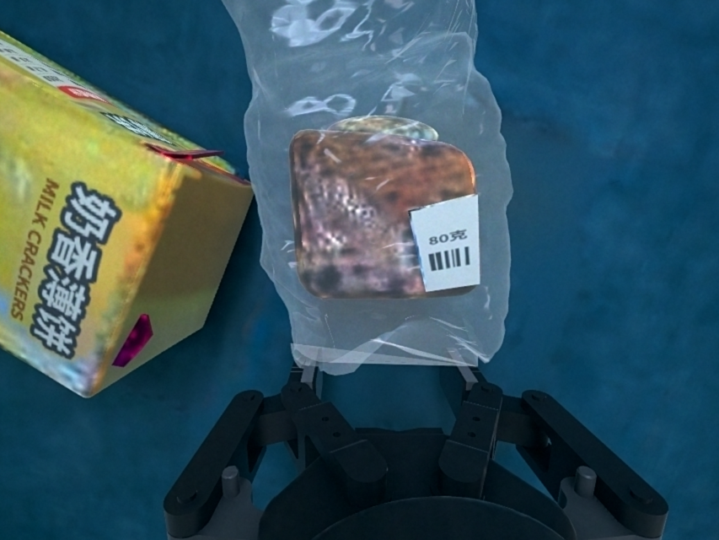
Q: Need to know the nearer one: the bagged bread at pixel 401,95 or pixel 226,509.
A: Pixel 226,509.
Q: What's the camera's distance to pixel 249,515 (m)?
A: Around 0.105 m.
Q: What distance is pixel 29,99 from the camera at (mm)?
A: Around 125 mm.
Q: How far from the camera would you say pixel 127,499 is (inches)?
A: Around 9.1 in.
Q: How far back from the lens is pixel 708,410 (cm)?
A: Around 22.8 cm.
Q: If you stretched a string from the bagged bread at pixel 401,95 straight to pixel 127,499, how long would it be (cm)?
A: Around 27.9 cm.
